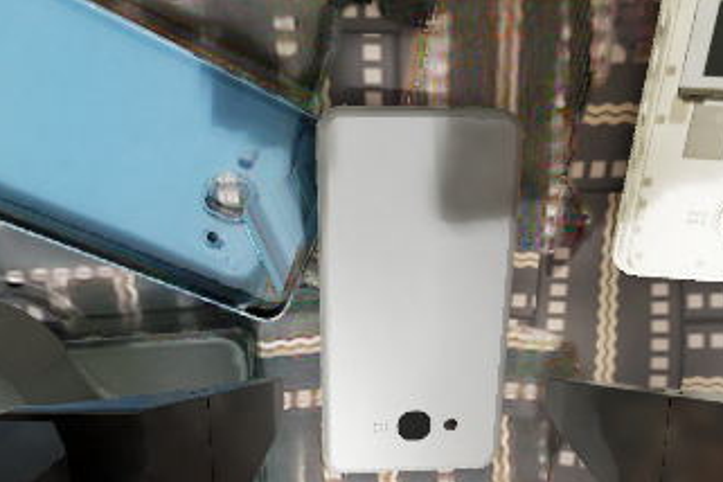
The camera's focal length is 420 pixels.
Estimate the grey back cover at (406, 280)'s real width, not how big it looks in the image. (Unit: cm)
roughly 7.3 cm
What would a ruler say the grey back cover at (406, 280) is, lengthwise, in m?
roughly 0.144 m
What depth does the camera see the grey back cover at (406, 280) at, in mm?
roughly 158 mm
